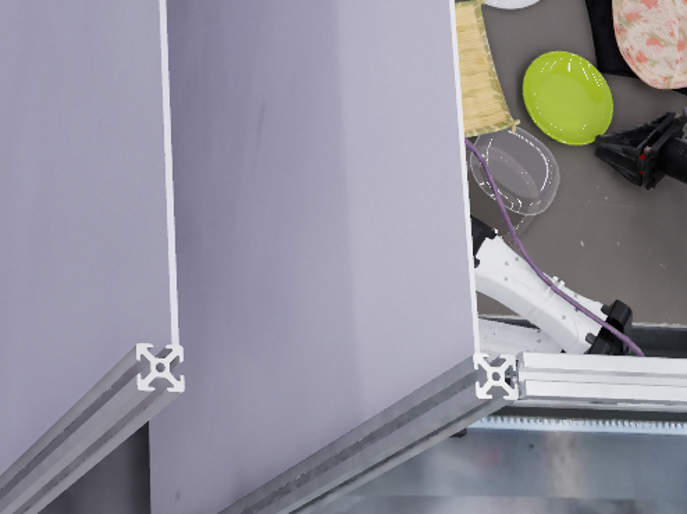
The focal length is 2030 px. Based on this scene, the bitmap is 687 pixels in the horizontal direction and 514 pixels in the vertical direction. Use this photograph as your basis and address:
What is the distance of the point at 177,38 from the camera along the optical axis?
278.2cm

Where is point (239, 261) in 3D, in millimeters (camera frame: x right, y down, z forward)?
(-125, 6, 2467)

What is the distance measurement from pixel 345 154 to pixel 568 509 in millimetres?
894

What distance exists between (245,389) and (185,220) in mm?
353

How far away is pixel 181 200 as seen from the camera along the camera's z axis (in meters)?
2.709

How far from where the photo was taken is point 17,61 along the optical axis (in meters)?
2.336

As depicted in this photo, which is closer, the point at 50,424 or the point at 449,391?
the point at 449,391

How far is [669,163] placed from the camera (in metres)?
3.008

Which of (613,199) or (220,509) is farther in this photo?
(613,199)

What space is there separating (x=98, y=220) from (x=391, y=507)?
36.69 inches

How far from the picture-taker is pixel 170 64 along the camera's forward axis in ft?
9.199

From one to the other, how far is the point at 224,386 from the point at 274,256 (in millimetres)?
218

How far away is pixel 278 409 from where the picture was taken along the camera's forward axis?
2302 millimetres

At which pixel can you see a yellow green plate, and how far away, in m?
(572, 97), 3.087 m

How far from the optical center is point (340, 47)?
2208 millimetres

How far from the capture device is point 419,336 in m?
1.954

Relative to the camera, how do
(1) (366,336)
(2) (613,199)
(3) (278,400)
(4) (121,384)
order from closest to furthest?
(4) (121,384) < (1) (366,336) < (3) (278,400) < (2) (613,199)

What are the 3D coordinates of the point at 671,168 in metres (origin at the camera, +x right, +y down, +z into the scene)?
(0.485, -0.131, 3.010)

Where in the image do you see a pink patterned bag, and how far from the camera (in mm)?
[669, 54], 3138 mm
